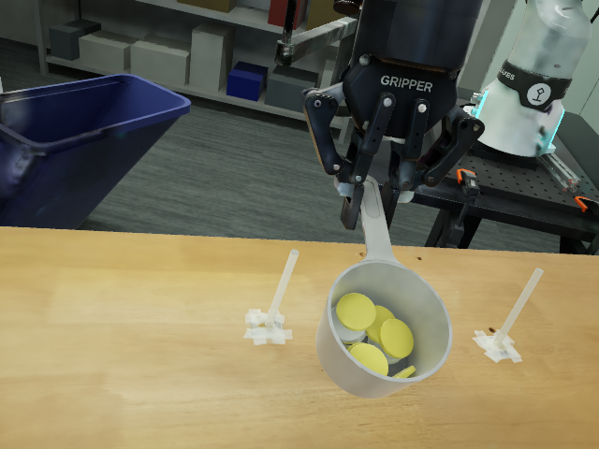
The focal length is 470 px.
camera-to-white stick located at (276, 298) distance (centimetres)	45
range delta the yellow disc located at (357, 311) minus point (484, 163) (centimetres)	-54
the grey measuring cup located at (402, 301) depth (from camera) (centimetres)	35
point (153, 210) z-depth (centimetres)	188
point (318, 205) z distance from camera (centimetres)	216
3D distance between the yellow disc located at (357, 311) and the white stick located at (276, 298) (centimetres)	13
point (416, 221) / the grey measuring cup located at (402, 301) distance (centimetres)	192
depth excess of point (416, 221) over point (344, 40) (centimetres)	132
